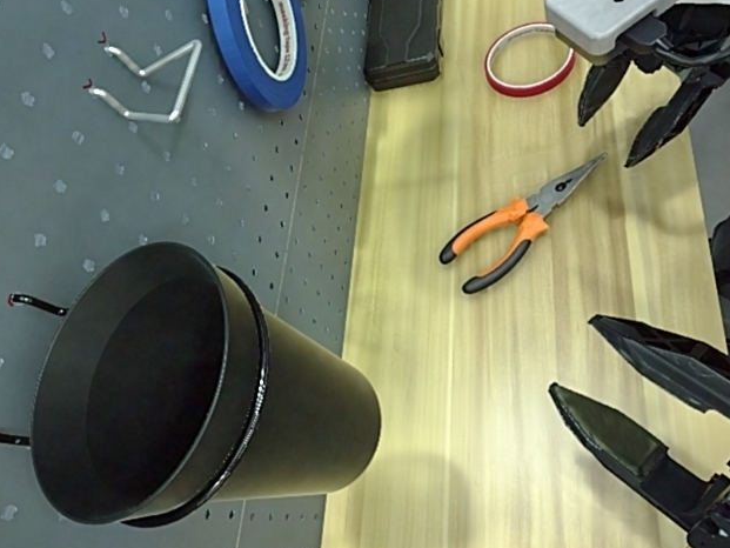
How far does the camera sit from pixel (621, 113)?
~484 millimeters.
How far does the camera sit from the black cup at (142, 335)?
~197 millimeters.
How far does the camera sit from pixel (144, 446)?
~191 millimeters.
